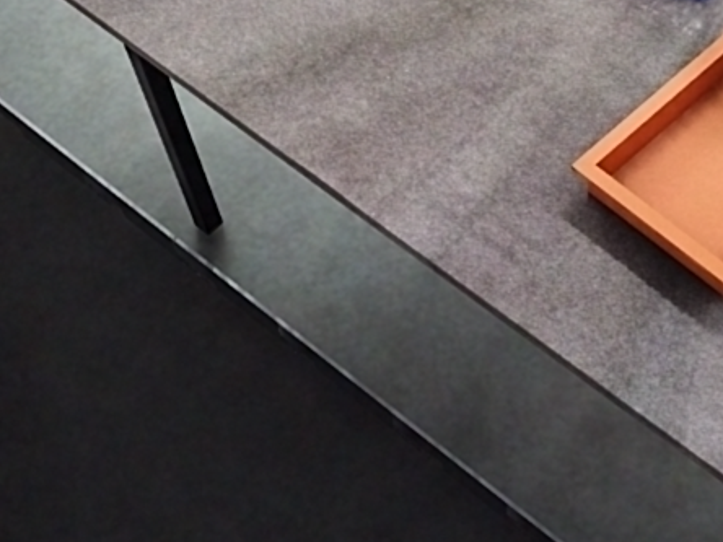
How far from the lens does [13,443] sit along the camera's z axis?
10.622 ft

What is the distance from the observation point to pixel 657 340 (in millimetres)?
2310

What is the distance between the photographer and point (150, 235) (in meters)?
3.427

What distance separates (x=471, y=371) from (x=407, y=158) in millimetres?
754

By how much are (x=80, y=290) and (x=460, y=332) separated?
72.9 centimetres

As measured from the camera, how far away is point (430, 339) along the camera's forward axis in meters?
3.230

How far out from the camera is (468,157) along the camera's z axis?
250.8cm

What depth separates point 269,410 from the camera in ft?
10.493

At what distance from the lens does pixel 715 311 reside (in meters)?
2.320

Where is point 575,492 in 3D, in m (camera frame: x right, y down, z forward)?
(0.364, 0.377, 3.029)

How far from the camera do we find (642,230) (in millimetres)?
2394

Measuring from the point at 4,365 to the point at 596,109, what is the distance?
1341 millimetres

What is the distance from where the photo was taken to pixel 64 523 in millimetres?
3138

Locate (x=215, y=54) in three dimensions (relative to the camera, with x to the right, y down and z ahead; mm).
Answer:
(-216, -322, 2673)

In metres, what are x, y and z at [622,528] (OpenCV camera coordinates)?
(0.438, 0.431, 2.982)
